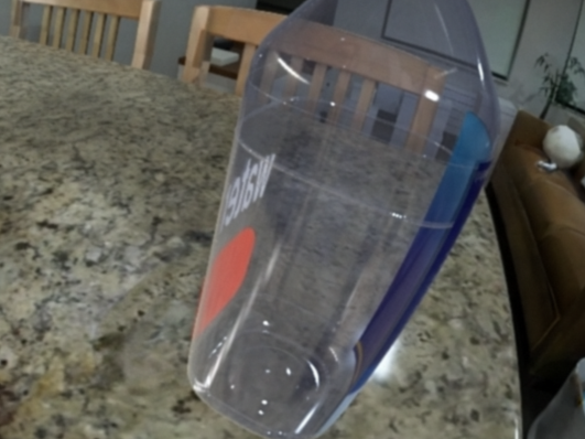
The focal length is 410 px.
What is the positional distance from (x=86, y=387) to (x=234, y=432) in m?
0.069

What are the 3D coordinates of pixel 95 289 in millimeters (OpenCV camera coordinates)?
(-107, 42, 209)

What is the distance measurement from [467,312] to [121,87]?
1.518 ft

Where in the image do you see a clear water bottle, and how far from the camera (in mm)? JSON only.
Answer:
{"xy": [389, 104], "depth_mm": 73}

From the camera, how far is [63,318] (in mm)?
186

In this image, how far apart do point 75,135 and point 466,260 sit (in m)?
0.369

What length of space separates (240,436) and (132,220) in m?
0.166

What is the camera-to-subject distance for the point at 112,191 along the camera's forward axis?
0.289 m

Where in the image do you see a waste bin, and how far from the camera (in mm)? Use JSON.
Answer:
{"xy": [566, 426], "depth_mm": 1037}

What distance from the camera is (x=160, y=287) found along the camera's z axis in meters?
0.226

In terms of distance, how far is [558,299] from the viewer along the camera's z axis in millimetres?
1477

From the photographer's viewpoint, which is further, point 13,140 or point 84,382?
point 13,140

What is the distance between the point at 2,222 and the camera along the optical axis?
225 mm

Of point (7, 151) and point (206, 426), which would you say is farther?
point (7, 151)

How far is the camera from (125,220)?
0.266 meters

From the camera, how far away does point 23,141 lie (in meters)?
0.313

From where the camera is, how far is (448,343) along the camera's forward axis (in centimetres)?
24.3

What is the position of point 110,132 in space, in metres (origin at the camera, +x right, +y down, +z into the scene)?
(-0.175, -0.082, 0.367)
